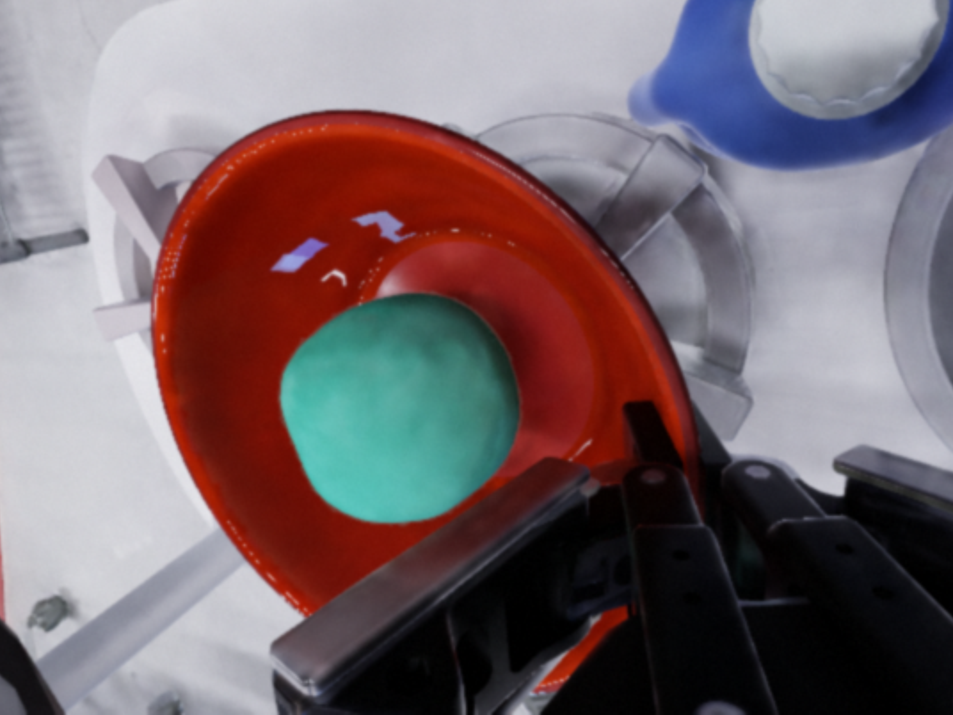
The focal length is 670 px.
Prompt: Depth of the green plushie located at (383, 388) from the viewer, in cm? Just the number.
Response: 15.9

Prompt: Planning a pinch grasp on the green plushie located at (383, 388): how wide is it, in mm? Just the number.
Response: 62

